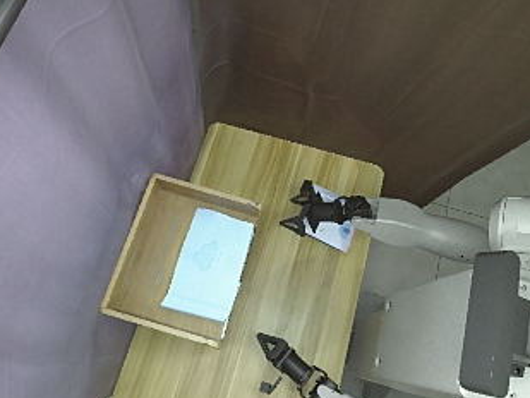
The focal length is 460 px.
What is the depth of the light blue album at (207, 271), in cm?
107.3
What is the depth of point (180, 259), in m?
1.070
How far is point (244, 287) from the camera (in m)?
1.396
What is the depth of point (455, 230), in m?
1.140
